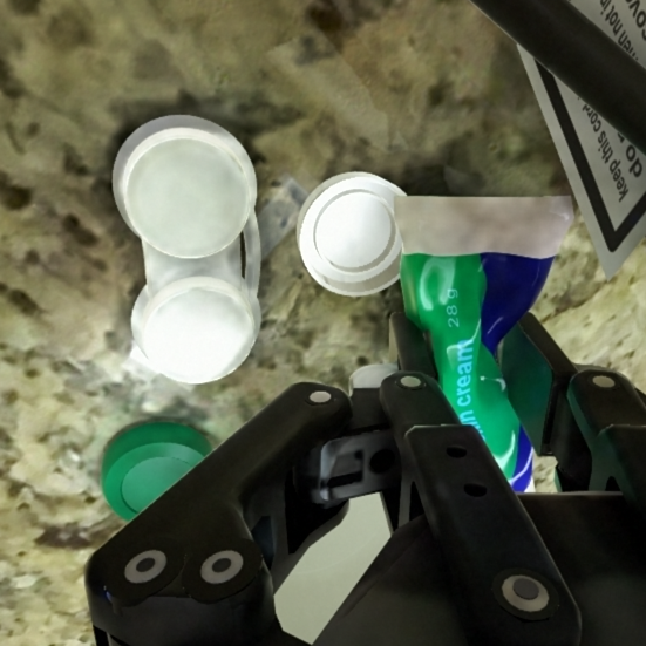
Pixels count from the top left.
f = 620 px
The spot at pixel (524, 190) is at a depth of 0.170 m.
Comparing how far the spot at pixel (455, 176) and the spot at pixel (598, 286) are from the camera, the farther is the spot at pixel (598, 286).
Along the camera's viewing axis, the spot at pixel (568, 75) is 0.087 m out.
